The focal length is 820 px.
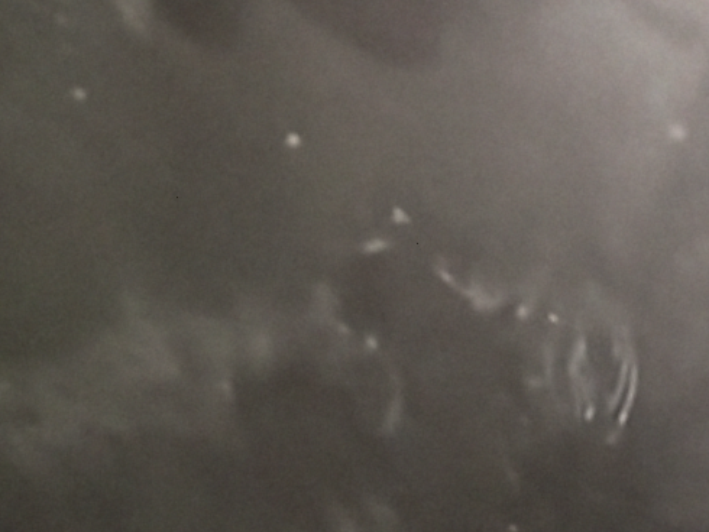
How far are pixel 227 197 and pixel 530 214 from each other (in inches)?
3.87

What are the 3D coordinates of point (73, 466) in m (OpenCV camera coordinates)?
(-0.093, 0.067, 0.275)

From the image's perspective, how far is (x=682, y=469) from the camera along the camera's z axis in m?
0.261

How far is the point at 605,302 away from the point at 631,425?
0.042 m

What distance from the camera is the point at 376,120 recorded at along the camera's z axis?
0.881ft

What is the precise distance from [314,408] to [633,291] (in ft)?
0.365

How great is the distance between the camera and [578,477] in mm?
264

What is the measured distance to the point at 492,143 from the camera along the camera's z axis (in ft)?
0.873

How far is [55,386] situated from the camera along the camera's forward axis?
0.276 metres

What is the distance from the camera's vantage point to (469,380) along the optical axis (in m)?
0.266

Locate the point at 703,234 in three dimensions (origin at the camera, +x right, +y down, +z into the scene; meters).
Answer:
(0.114, -0.010, 0.261)

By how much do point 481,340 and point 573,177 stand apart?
0.061 meters

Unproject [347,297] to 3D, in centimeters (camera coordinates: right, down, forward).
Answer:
(-0.2, 1.1, 26.9)

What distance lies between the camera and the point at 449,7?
26.7 cm

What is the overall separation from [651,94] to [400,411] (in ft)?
0.430

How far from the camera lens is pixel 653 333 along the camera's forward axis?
0.860ft

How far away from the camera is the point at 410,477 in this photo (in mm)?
267
